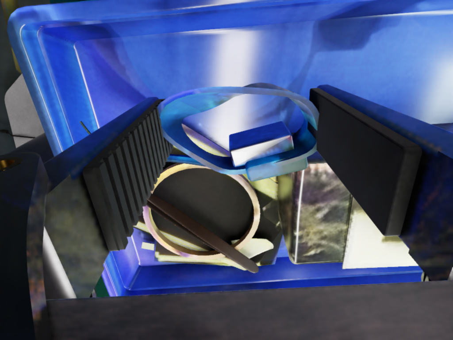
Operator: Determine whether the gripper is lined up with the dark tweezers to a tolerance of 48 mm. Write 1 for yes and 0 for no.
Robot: 0
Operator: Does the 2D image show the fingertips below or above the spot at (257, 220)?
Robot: above
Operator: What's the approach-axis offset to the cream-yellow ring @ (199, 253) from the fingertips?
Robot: ~52 mm
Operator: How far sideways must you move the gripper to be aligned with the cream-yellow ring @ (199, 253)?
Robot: 26 mm left
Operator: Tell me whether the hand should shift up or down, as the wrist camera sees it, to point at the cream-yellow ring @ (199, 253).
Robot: down
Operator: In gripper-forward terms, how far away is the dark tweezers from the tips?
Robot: ~42 mm
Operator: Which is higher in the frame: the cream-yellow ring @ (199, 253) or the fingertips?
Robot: the fingertips
